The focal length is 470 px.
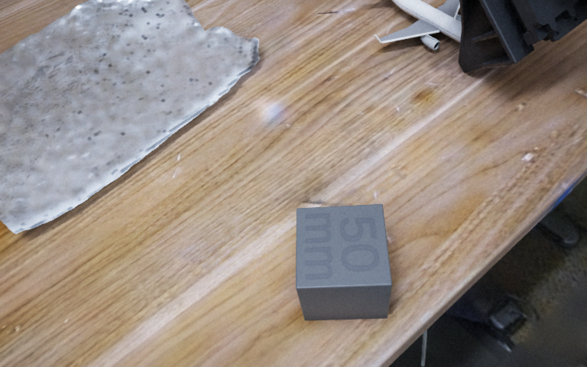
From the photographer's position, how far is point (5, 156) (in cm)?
41.2

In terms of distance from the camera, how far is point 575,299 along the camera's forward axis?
1113 millimetres

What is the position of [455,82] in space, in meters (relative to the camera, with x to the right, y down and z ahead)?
(0.138, -0.086, 0.405)

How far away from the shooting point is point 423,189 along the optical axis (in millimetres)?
346

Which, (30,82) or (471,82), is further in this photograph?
(30,82)

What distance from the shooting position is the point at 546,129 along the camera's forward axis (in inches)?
14.39

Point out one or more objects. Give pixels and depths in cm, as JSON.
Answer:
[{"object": "dark grey cube", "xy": [356, 238], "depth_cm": 27.1}]

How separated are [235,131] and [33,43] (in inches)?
10.62

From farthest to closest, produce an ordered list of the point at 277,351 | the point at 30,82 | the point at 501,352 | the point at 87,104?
the point at 501,352 → the point at 30,82 → the point at 87,104 → the point at 277,351

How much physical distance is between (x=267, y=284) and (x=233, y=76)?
208 millimetres

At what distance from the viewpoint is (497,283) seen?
1.157m

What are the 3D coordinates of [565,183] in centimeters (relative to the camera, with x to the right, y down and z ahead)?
(19.3, 0.0, 33.6)

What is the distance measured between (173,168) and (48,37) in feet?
0.814

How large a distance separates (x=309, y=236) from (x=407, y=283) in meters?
0.079

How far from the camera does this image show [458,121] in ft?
1.246

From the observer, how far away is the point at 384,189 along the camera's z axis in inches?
13.78

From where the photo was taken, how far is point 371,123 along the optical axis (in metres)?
0.389

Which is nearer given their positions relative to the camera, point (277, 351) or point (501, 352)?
point (277, 351)
